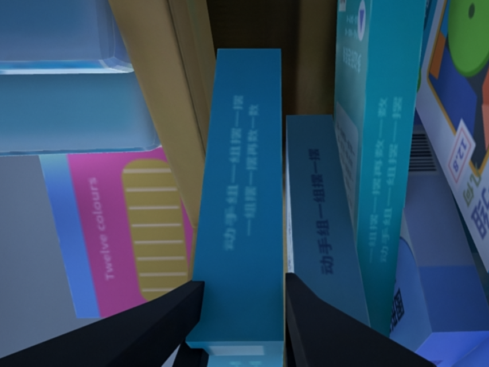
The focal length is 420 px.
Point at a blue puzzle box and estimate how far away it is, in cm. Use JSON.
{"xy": [249, 113], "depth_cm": 15.3}
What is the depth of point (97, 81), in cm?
23.0
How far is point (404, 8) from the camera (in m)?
0.14
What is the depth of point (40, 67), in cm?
18.7
